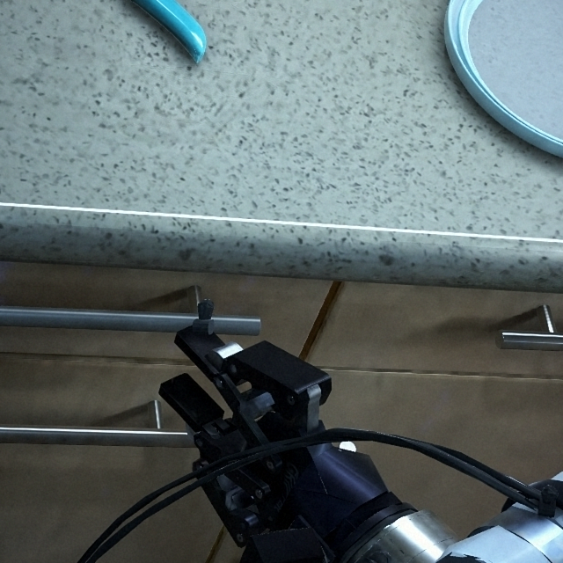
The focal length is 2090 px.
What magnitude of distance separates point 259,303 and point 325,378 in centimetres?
15.6

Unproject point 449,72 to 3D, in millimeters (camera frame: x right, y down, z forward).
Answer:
(108, -135, 1345)

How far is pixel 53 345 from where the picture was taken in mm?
1313

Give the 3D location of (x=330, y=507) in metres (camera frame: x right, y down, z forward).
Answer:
(0.027, 0.124, 1.149)

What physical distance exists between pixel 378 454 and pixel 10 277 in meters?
0.342

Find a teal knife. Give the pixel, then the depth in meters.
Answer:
[189, 33], 1.284 meters

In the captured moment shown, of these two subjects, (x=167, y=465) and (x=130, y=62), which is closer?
(x=130, y=62)

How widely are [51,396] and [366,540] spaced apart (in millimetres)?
299

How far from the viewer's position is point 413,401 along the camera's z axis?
1424mm

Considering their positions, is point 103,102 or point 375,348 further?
point 375,348

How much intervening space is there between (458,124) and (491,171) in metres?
0.040

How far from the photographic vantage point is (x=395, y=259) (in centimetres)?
124.2

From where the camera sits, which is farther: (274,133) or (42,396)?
(42,396)

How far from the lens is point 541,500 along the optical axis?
3.405 ft

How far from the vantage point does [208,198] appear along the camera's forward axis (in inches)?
48.05

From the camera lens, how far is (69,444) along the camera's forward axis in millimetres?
1344

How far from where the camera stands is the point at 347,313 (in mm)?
1330

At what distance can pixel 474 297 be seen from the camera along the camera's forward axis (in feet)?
4.388
